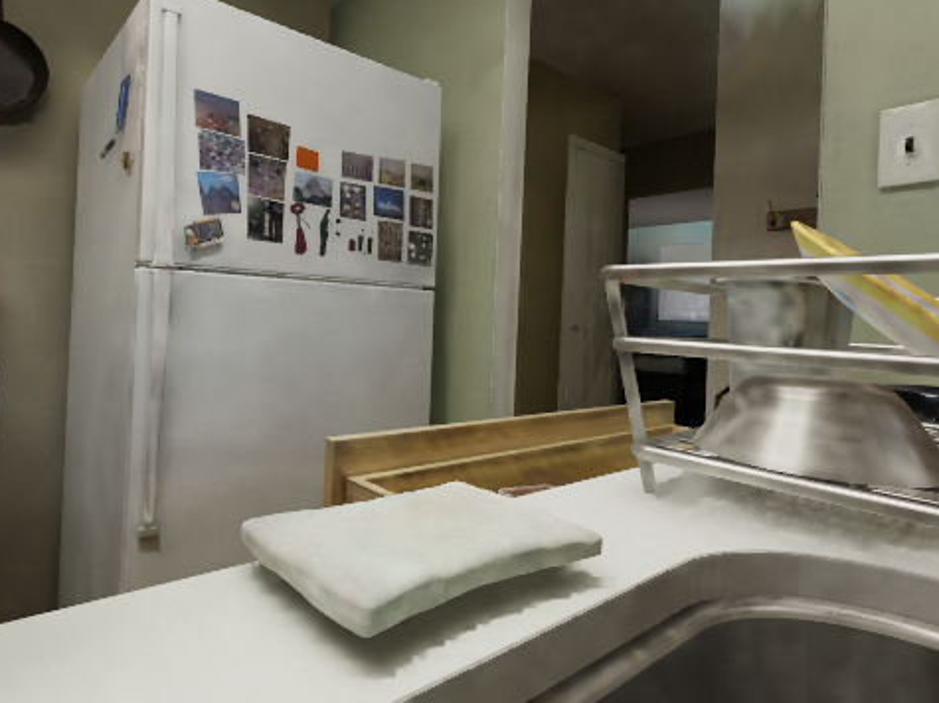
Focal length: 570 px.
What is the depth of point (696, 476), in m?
0.356
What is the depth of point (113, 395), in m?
1.203
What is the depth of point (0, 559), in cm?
161.9
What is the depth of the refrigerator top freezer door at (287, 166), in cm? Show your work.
Real span ≈ 54.2 cm
Endpoints: (279, 274), (298, 33)
Span in pixels = √((298 − 279)² + (274 − 33)²) = 242 px
Distance from the camera = focal length × real span ÷ span in pixels = 570 × 54.2 ÷ 242 = 127.7 cm
